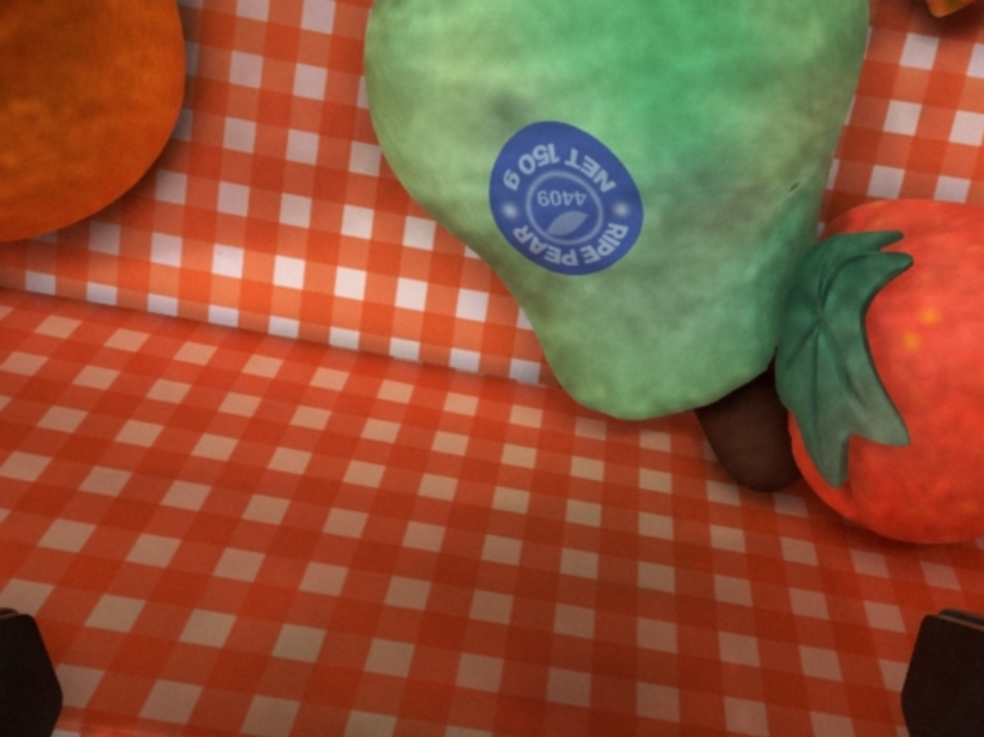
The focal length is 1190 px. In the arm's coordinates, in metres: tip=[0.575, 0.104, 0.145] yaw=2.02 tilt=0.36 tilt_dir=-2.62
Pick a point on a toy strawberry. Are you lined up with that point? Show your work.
Toy strawberry: at (914, 362)
Spot straight below the gripper: (529, 344)
Offset right in the image ≈ 0.052 m
Offset up in the image ≈ 0.011 m
Image right, in the arm's axes = (cos(yaw), sin(yaw)) = (cos(2.02), sin(2.02)) = (-0.434, 0.901)
Image up, in the arm's axes = (-sin(yaw), cos(yaw)) = (-0.901, -0.434)
Move = offset right · image right + offset up · image up = 0.052 · (-0.434, 0.901) + 0.011 · (-0.901, -0.434) = (-0.032, 0.042) m
New position = tip + move = (0.575, 0.104) + (-0.032, 0.042) = (0.543, 0.146) m
Distance to move = √((-0.032)² + 0.042²) = 0.053 m
Lined up (within 0.02 m)? 0.053 ≥ 0.02, so no
